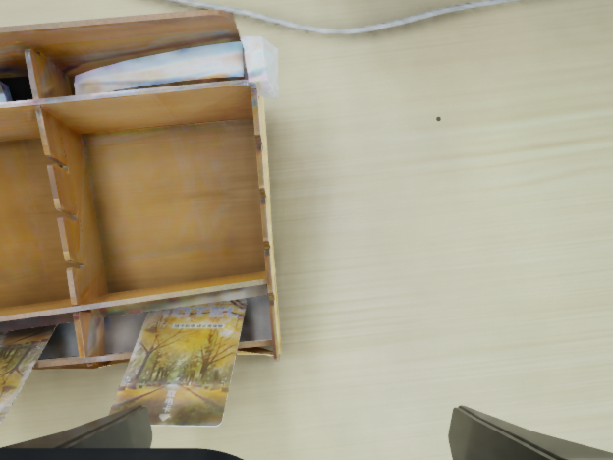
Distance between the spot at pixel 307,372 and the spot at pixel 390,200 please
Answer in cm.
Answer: 12
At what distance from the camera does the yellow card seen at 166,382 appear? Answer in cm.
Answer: 32
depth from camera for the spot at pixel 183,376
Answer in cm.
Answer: 32
